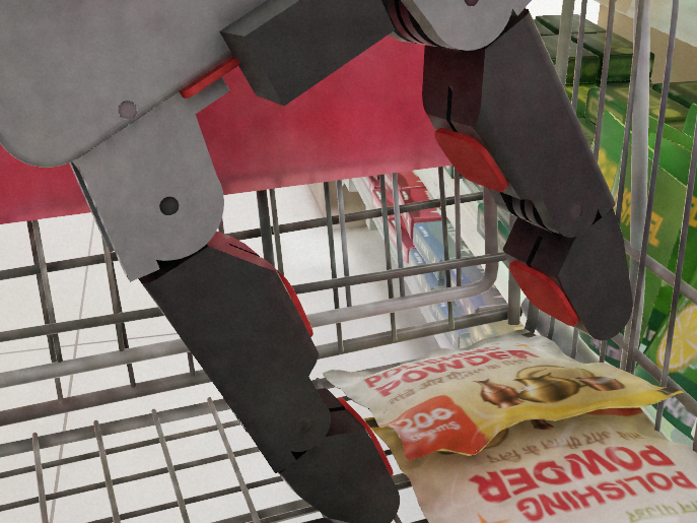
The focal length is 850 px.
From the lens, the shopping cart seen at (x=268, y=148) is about 41.2cm away.
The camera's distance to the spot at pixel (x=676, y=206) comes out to 52.9cm.
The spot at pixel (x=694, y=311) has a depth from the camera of 52.6cm.
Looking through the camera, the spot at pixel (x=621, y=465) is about 35.4cm away.
